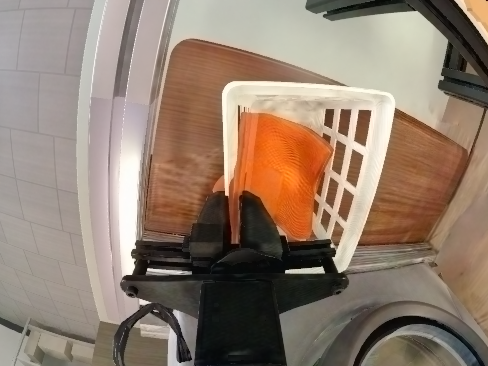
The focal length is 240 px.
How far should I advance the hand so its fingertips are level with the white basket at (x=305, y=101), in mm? 57 mm
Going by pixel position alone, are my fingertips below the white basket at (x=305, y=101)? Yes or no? yes
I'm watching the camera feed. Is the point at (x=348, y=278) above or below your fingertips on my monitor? below
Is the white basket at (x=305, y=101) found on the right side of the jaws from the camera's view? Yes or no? yes
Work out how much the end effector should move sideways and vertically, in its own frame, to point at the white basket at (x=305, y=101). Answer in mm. right 57 mm / up 57 mm
